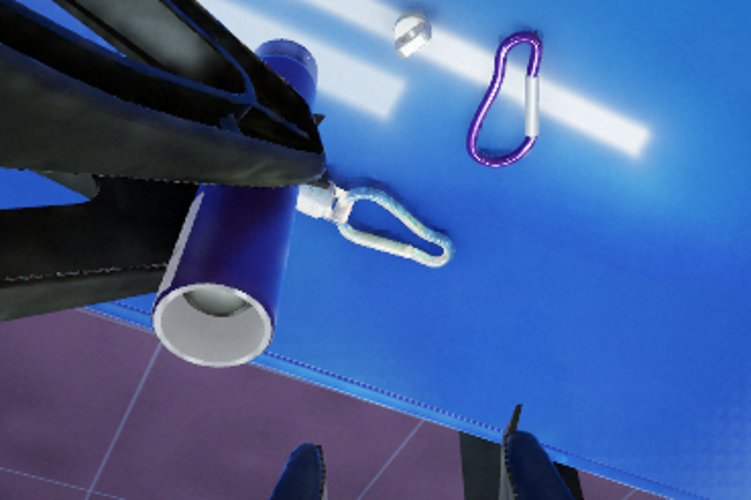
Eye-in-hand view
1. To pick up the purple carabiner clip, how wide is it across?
Something like 0.017 meters.
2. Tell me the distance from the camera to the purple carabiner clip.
Looks like 0.226 meters.
